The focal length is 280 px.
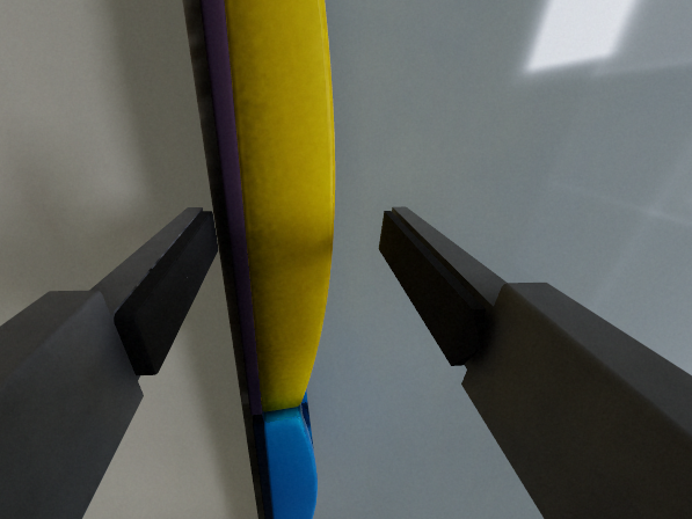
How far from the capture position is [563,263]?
0.181 meters

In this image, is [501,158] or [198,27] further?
[501,158]

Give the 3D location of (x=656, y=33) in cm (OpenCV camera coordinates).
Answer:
(11.8, -8.9, 13.2)

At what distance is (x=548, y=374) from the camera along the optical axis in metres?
0.036

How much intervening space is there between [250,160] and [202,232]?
0.021 meters

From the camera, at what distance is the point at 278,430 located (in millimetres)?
116

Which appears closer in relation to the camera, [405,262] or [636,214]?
[405,262]

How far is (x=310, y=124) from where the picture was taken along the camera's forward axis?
66mm

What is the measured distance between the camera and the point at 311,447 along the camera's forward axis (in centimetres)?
13.0

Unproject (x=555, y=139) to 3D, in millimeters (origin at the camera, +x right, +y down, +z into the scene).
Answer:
(92, -54, 146)

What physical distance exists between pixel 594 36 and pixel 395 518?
42.5 centimetres

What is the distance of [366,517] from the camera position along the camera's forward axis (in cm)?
31.4

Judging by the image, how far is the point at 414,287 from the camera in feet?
0.209

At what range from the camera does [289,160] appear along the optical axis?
0.222 ft

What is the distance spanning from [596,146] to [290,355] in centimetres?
16.7

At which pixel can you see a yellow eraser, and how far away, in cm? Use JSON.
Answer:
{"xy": [272, 78], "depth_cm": 5.9}

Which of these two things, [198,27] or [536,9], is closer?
[198,27]

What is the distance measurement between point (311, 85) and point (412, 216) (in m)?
0.040
